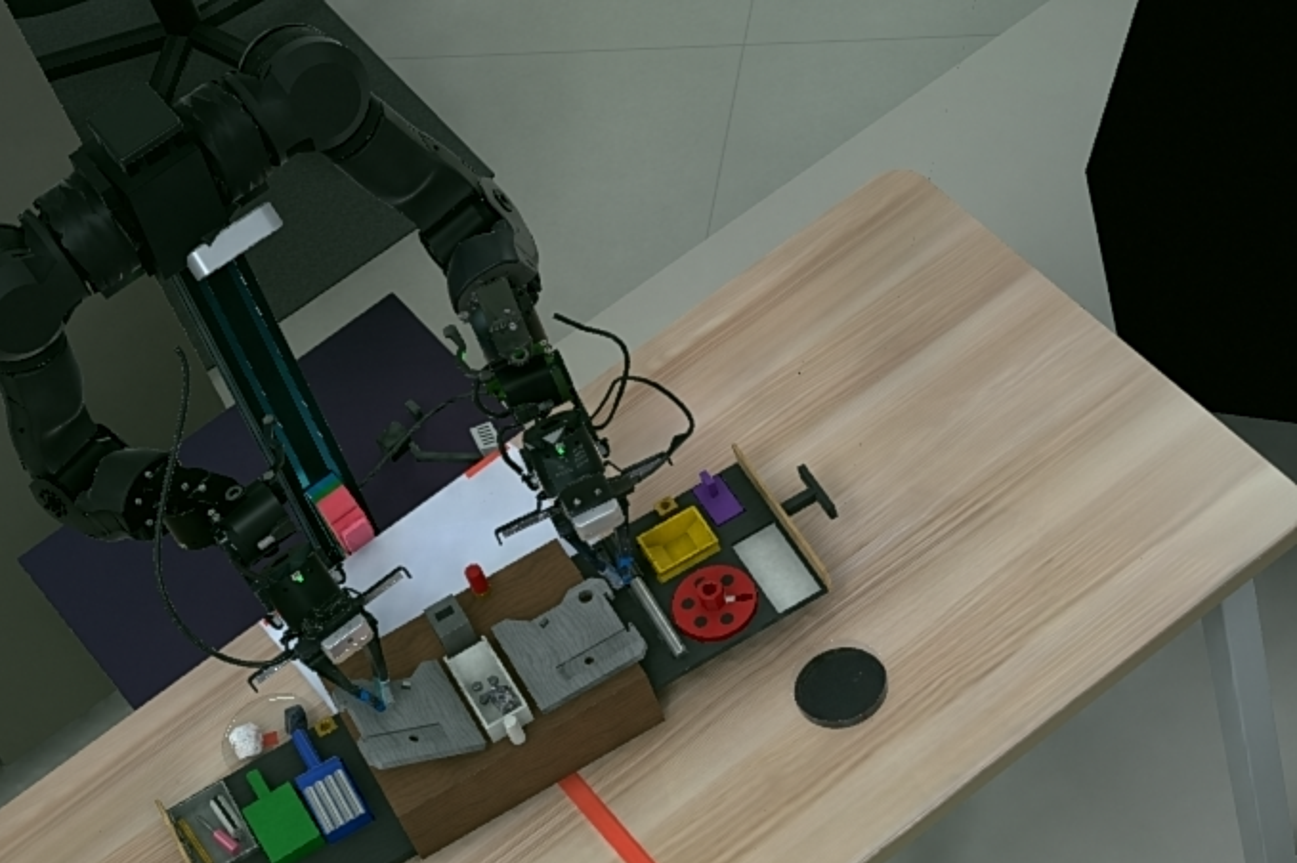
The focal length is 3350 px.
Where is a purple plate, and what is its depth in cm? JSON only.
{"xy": [722, 510], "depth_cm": 305.8}
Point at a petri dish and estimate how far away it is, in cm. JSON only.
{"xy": [849, 686], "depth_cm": 296.9}
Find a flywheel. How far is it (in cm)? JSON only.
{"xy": [717, 613], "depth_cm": 298.7}
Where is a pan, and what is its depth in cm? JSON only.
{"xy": [468, 671], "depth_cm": 297.6}
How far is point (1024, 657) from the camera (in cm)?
294.4
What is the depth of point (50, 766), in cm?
408.6
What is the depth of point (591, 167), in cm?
444.6
